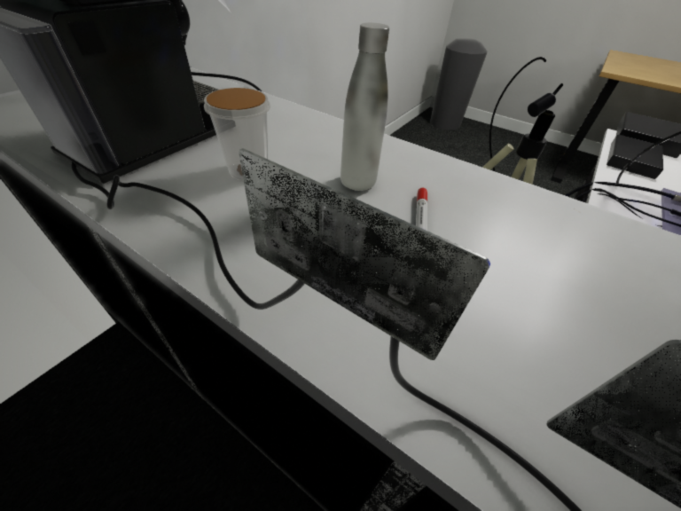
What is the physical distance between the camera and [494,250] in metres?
0.502

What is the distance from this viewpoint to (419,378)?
351 millimetres

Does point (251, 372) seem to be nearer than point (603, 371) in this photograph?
No

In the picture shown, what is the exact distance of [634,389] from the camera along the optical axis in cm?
12.6

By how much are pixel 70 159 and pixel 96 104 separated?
153 mm

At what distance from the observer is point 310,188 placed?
169 millimetres

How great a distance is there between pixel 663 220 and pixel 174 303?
119.4 cm

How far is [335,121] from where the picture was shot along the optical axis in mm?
805

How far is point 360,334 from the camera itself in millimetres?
385

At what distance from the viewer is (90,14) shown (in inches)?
17.88

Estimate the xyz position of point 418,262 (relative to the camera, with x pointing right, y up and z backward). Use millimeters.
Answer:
(37, -3, -154)

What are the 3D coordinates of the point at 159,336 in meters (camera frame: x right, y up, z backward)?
(-0.466, -0.209, -0.829)

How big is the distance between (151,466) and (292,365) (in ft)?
3.374

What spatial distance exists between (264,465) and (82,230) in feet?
2.894

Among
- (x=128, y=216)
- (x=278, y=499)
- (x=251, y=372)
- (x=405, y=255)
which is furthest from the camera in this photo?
(x=278, y=499)

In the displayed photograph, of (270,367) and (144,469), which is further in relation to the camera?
(144,469)

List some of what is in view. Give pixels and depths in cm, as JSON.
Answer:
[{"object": "clear plastic pot", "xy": [230, 118], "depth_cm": 50.1}, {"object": "steel water bottle", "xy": [357, 142], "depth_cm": 52.5}]

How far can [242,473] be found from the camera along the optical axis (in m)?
1.026
